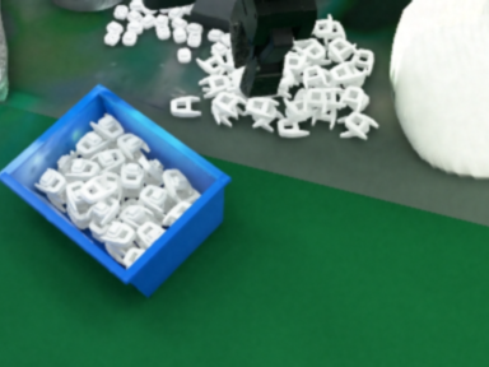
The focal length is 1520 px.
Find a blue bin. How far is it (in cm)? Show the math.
Position in the image: (184, 157)
Edge pixels: (51, 126), (197, 247)
Size in the image = √((197 - 51)² + (247 - 126)²) = 190 px
True size ≈ 18.4 cm
Distance from the camera = focal length × true size / size in the image = 1520 × 18.4 / 190 = 147.2 cm
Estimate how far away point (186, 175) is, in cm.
144.3
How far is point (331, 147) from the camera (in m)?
1.512
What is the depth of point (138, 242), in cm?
142.7
